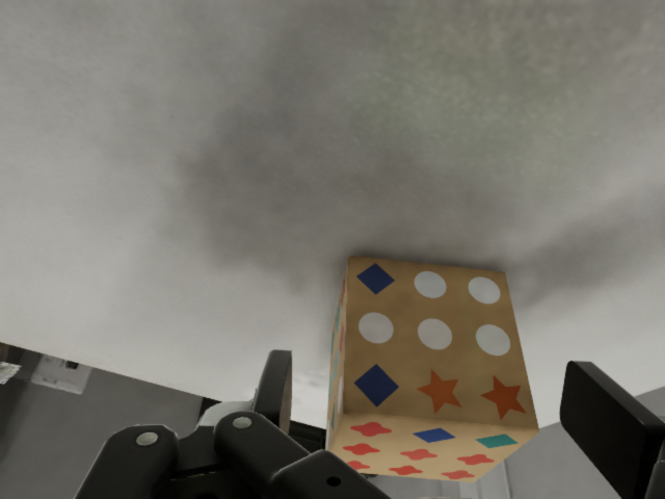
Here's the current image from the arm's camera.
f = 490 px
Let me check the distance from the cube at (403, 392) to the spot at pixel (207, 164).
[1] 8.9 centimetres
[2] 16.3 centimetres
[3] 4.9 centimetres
1
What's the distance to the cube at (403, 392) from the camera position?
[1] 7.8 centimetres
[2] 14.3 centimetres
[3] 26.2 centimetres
2
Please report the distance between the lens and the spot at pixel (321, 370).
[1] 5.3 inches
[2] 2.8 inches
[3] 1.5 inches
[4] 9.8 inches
4
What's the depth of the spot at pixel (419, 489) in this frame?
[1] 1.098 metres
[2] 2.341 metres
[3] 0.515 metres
1
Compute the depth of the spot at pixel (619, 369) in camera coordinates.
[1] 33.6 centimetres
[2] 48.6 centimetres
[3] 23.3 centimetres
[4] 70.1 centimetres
3
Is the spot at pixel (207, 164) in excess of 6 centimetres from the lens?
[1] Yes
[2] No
1
